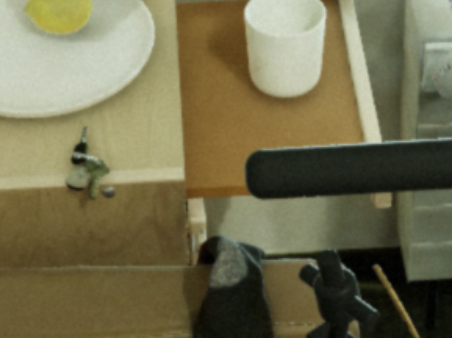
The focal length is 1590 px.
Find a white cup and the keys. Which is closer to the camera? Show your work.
White cup: pixel (299, 30), depth ≈ 183.8 cm
Keys: pixel (78, 174), depth ≈ 166.6 cm
Depths: 166.6 < 183.8
Closer: keys
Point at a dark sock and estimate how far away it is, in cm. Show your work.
Position in the image: (226, 327)
Endpoints: (194, 325), (270, 318)
Apparent size = sqrt((270 - 194)^2 + (325 - 318)^2) = 76 px
Real size ≈ 7.4 cm
Distance from the camera = focal length * real size / apparent size = 1590 * 7.4 / 76 = 154.8 cm
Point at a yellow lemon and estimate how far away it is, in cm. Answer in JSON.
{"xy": [60, 3], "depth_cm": 181.2}
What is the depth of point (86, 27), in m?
1.863
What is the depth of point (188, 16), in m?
1.947
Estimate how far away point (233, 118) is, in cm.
179.4
